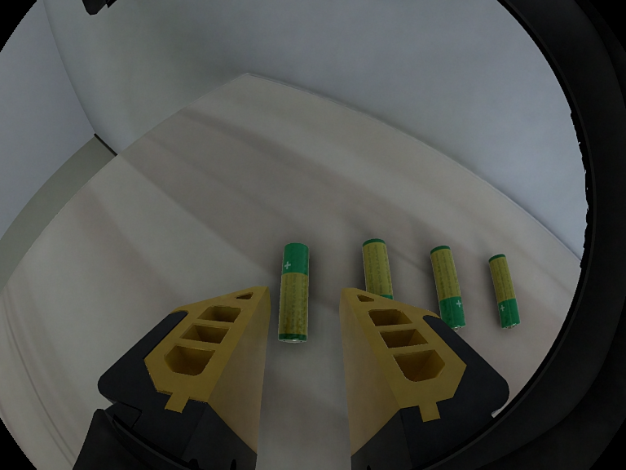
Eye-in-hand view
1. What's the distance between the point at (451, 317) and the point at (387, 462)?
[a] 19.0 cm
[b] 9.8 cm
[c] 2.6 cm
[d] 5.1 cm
b
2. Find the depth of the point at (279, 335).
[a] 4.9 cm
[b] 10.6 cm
b
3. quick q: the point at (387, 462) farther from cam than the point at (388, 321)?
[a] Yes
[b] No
b
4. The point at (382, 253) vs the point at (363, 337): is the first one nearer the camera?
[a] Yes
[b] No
b
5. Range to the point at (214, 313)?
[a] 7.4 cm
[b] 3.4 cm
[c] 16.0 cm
a
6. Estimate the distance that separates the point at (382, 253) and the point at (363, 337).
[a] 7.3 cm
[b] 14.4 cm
a
